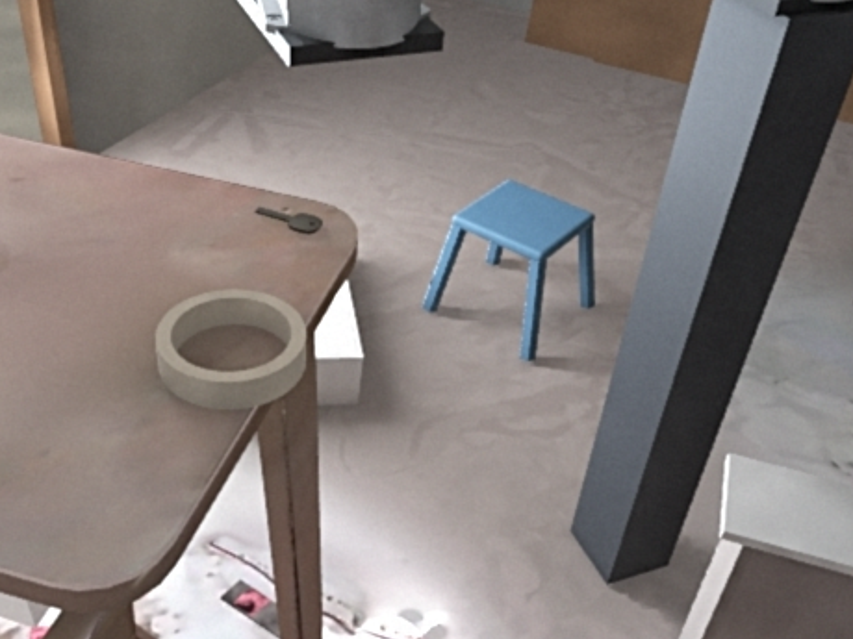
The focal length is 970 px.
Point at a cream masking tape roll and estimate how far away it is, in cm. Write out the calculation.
Pixel: (188, 382)
Edges: (155, 349), (305, 349)
Size in pixels = 305 − 155 = 150 px
Actual size ≈ 9.0 cm
Distance = focal length × actual size / size in pixels = 970 × 9.0 / 150 = 58.2 cm
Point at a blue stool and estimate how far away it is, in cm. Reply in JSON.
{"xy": [549, 217], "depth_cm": 235.7}
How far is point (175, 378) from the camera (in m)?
0.573
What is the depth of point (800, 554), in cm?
134.5
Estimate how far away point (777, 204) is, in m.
1.364
